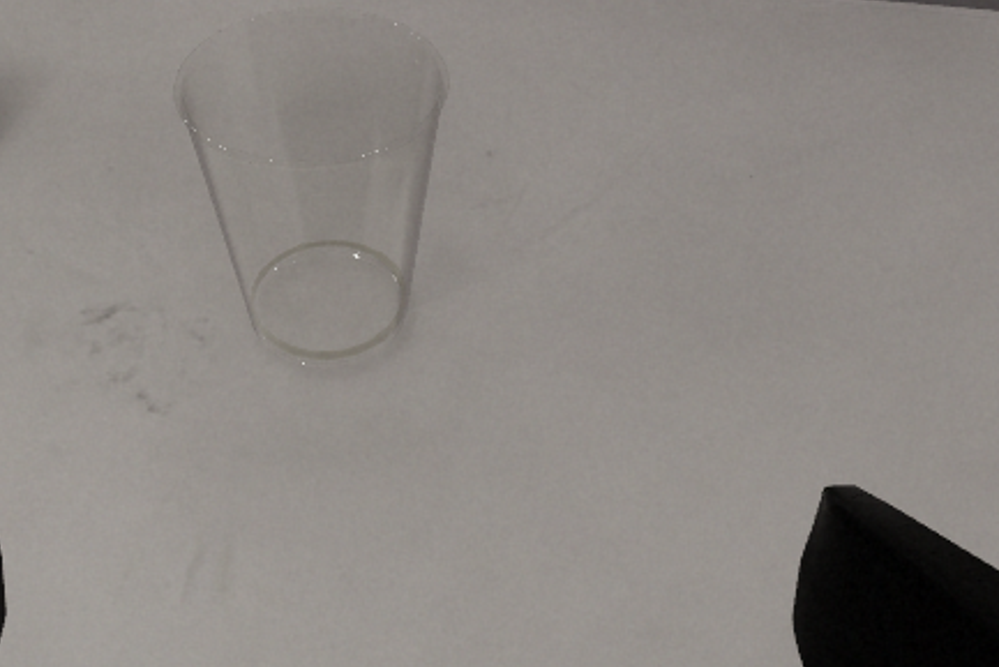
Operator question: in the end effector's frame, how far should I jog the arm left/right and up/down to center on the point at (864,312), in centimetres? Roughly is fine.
The in-plane displacement from the gripper axis to the point at (864,312) amounts to 16 cm to the right and 4 cm down.
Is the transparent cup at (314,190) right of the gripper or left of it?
For alignment with the transparent cup at (314,190), the direction of travel is left.
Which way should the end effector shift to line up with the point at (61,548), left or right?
For alignment with the point at (61,548), the direction of travel is left.
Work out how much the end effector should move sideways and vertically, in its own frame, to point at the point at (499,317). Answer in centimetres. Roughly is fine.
The alignment correction needed for the point at (499,317) in the end effector's frame is 3 cm to the right and 4 cm down.
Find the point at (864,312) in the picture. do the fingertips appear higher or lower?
In the picture, the fingertips appear lower than the point at (864,312).
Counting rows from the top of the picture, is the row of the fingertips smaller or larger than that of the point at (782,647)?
The row number is smaller for the fingertips.
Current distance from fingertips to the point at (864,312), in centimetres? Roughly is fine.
The distance separating the point at (864,312) from the fingertips is 26 cm.
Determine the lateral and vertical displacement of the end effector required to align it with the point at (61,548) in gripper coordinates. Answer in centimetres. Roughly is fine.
In the end effector's frame, pointing the fingers straight at the point at (61,548) calls for a shift of 9 cm to the left and 8 cm down.
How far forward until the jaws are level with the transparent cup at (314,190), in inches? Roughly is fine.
Counting only the direction the gripper points, the transparent cup at (314,190) is ahead of the jaw tips by 5 in.
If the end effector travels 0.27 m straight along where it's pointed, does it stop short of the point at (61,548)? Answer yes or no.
No
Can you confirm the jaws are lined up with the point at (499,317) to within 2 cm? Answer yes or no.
No
